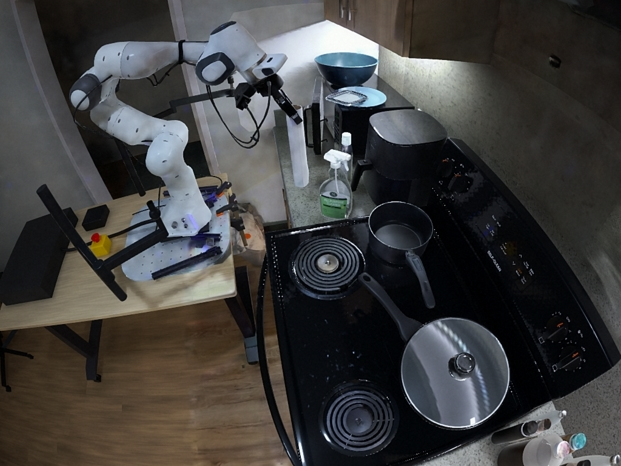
How do the large blue bowl at 350,74 and the black pot at 391,230 compare, which is closer to the camera? Return JSON.
=> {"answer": "black pot"}
Depth estimate for pixel 516,249, please. Give it in centimeters. A rough figure will do. Return JSON.
=> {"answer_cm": 59}
Estimate how far from the lens the clear spray bottle at 339,185 is. Give it in centimeters. A rough figure will do. Return JSON.
=> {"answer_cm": 97}
how far away is the container lid at 352,98 from the camera in this shot
Give it in centimeters. A rough figure will do. Return JSON.
=> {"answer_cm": 116}
quick q: pixel 137,261 under 200 cm from the cam? Return JSON.
=> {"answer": true}
For this image, determine the depth of pixel 407,235. Give it in centimeters. A rough figure will do. Return JSON.
=> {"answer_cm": 93}
